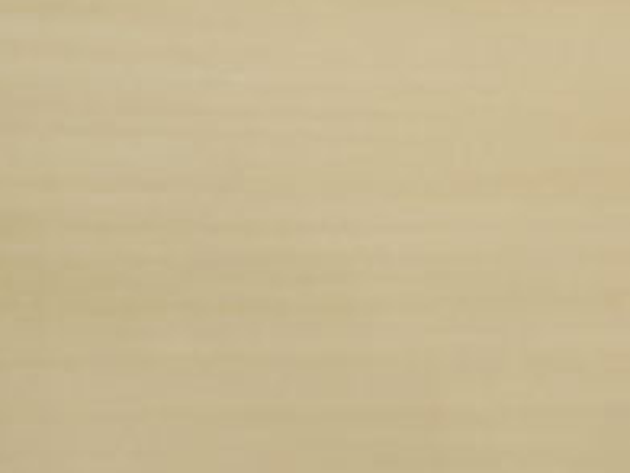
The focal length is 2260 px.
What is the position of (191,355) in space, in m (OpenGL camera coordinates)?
(-0.021, -0.020, -0.389)

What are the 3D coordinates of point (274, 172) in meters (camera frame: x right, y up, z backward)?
(-0.007, 0.011, -0.404)

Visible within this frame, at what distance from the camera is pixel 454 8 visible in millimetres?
418

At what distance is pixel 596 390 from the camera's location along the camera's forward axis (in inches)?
15.19

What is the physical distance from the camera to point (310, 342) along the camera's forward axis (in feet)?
1.28

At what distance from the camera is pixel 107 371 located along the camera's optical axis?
1.274 feet

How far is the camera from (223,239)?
0.40m

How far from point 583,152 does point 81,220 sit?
9.0 centimetres

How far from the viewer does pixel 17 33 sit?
41.6cm

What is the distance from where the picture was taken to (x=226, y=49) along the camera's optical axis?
414 millimetres

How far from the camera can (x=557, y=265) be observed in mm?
396

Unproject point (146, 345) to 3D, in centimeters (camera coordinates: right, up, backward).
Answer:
(-2.9, -1.9, -39.0)

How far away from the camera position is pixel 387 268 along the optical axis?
39.6 centimetres
